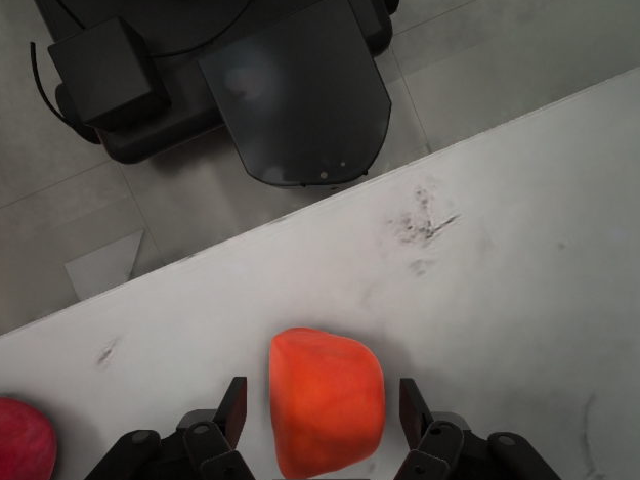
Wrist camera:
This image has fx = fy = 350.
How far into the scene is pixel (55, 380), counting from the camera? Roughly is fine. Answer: 0.19 m
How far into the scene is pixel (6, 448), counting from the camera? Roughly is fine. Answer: 0.16 m
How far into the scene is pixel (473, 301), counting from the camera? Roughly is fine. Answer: 0.19 m
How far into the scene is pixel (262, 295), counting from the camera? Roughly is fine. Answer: 0.19 m
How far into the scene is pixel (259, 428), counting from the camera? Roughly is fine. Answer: 0.20 m
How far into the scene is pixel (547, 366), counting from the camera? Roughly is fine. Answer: 0.19 m
